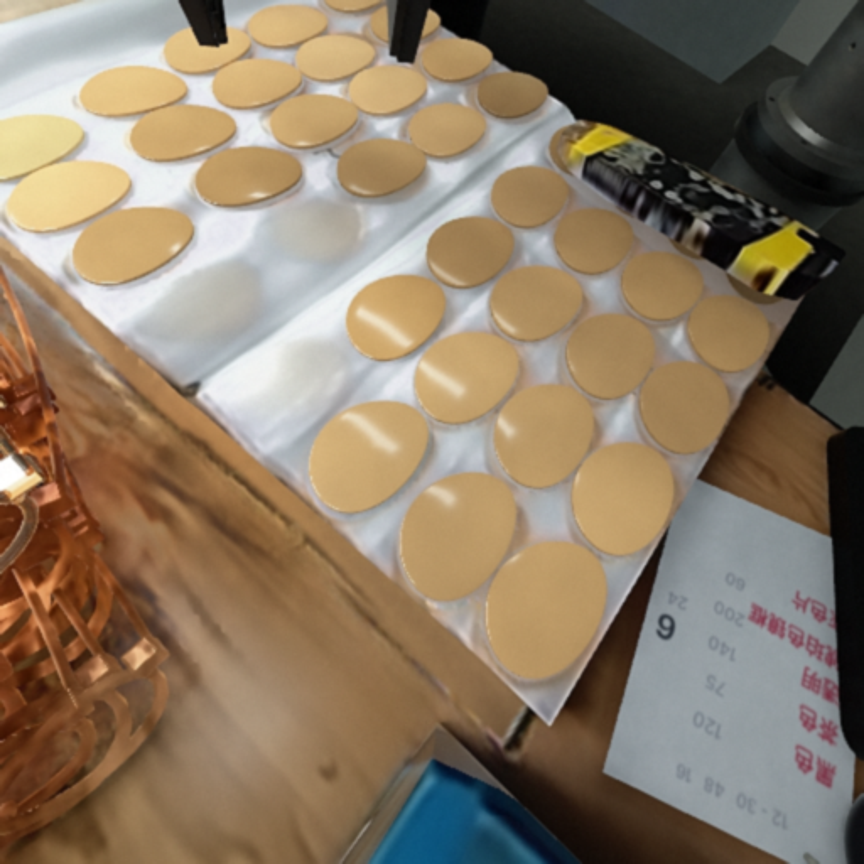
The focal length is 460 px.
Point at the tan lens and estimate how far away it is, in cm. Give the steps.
Location: (399, 319)
Edge pixels: (346, 318), (441, 318)
Size in pixels = 441 - 346 = 95 px
Physical size ~ 4.0 cm
Distance = focal length * physical size / size in pixels = 460 * 4.0 / 95 = 19.4 cm
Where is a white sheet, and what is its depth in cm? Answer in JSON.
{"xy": [242, 351], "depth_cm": 18.9}
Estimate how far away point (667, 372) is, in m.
0.202
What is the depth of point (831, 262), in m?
0.213
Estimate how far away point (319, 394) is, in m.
0.180
